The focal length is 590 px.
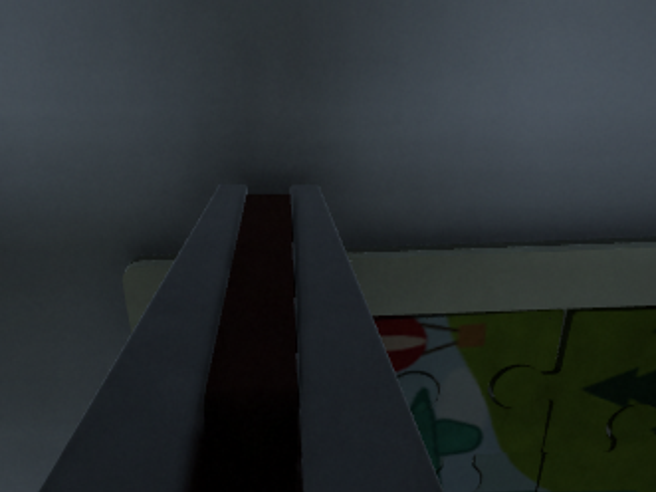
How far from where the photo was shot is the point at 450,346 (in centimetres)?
9.4

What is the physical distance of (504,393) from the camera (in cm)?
9.9

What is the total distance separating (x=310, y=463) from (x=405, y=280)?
6.2cm

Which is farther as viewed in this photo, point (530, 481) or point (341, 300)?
point (530, 481)

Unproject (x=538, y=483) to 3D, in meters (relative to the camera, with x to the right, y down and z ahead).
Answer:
(0.037, 0.042, 0.109)

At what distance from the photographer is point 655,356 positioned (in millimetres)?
98

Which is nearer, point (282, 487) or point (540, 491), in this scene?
point (282, 487)

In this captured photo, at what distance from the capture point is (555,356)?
0.096 meters

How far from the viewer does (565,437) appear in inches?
4.09

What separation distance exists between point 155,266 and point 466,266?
45 millimetres

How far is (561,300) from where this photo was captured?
9.2 centimetres

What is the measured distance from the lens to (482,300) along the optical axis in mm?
91

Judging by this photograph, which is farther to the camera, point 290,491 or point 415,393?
point 415,393

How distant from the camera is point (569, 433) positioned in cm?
10.4

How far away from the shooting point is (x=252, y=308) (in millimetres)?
43

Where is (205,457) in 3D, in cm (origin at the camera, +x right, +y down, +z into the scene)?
(-0.7, 1.2, 3.4)

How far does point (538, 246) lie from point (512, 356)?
1.8cm

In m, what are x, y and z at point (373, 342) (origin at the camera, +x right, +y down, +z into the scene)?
(0.003, 0.006, 0.038)

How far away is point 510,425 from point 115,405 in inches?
3.36
